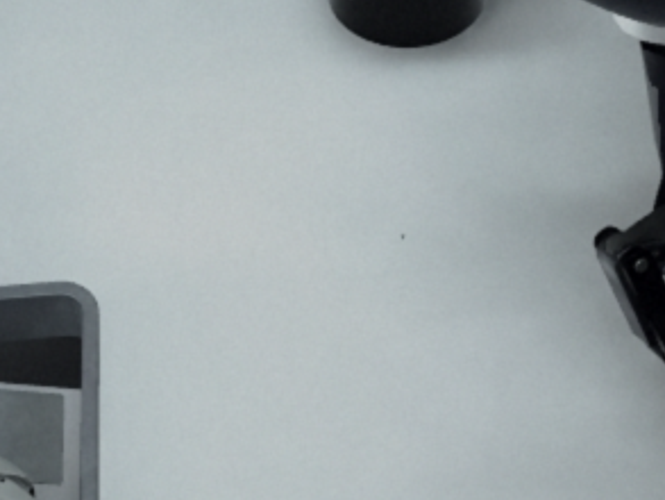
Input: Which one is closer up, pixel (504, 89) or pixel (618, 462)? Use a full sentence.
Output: Of pixel (504, 89) and pixel (618, 462), the one in front from the camera's view is pixel (618, 462).
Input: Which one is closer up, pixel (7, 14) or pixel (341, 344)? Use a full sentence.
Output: Of pixel (7, 14) and pixel (341, 344), the one in front from the camera's view is pixel (341, 344).
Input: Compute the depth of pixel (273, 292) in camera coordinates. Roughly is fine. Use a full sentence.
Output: From the lens, pixel (273, 292) is about 0.74 metres away.
